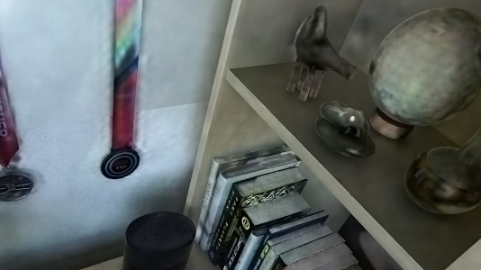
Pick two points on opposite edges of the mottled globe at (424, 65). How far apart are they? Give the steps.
True size: about 13.1 cm
Endpoints: (424, 11), (424, 124)
Apparent size = 124 - 11 = 113 px
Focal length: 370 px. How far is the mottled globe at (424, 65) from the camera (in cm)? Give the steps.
Distance from the camera = focal length * true size / apparent size = 370 * 13.1 / 113 = 42.9 cm
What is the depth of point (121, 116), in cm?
69.2
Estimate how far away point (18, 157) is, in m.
0.657
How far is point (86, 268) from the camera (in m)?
0.809
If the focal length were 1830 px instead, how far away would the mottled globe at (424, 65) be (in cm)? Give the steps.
Distance from the camera = focal length * true size / apparent size = 1830 * 13.1 / 113 = 212.2 cm
